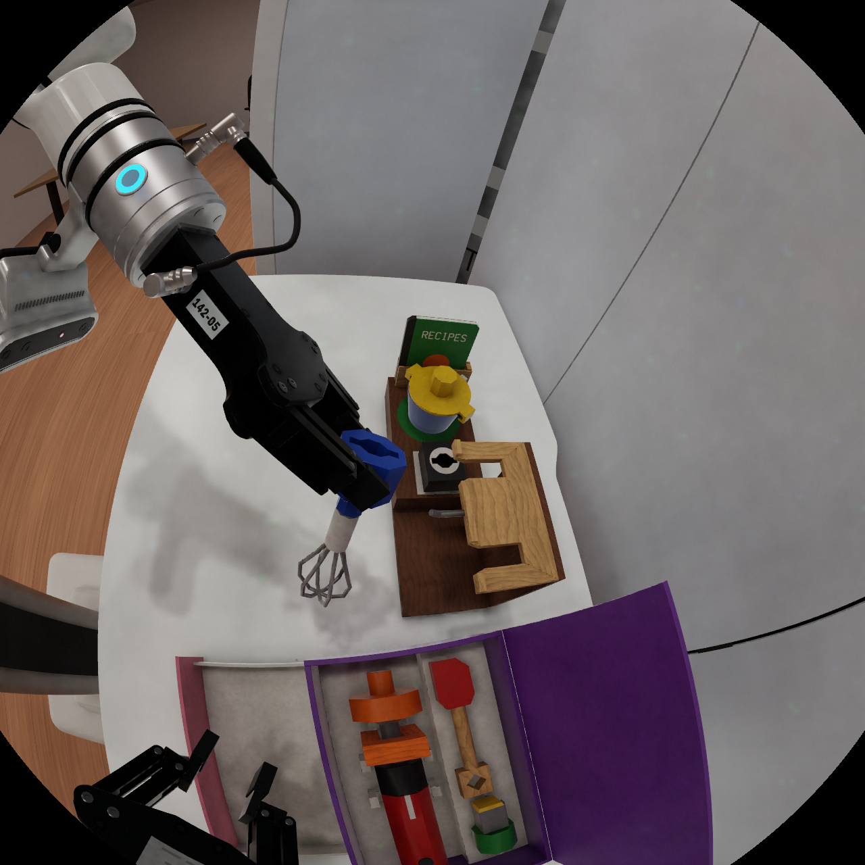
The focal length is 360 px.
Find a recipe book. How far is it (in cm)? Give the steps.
Position in the image: (433, 340)
Edge pixels: (400, 347), (468, 354)
Span in the image = √((468 − 400)² + (354 − 347)²) = 68 px
Physical span ≈ 8.1 cm
Depth = focal length × physical span ÷ span in the image = 360 × 8.1 ÷ 68 = 42.9 cm
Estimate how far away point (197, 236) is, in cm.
11.5
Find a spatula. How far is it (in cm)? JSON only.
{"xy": [453, 672], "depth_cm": 22.8}
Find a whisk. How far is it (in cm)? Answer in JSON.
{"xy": [342, 531], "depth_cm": 18.8}
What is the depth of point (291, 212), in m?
0.573
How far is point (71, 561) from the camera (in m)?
0.547
